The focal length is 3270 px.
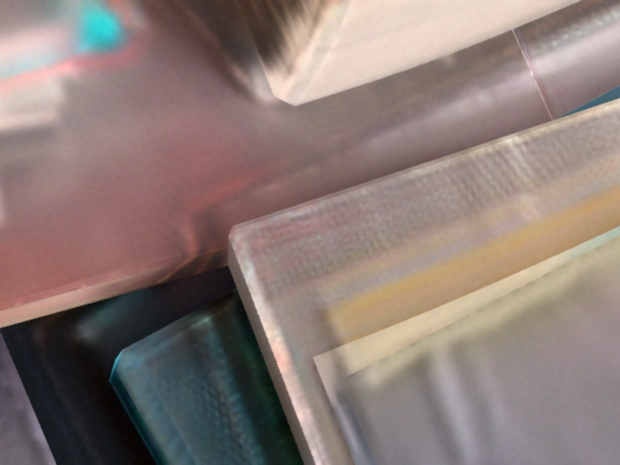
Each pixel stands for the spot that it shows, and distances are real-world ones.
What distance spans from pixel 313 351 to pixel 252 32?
65 millimetres

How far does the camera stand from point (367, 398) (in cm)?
58.0

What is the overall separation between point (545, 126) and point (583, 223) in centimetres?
2.0

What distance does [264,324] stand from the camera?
1.926 feet

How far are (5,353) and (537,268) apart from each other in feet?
0.325

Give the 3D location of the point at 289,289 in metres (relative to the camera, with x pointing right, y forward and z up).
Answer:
(-0.004, 0.589, -0.010)

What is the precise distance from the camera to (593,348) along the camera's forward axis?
58.7 cm

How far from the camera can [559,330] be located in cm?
58.8

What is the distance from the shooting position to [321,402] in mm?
582

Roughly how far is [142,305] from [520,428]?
0.268 feet

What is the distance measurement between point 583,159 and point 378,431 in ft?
0.219

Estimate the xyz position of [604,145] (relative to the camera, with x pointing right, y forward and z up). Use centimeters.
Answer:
(5.4, 60.4, 1.6)

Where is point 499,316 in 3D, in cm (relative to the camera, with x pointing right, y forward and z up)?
(3.4, 58.7, -1.5)

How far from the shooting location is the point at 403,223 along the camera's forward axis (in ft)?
1.952

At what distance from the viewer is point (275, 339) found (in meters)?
0.586

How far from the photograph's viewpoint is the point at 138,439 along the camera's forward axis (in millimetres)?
609

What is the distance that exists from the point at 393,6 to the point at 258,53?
36mm

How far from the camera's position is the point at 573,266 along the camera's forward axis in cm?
59.2
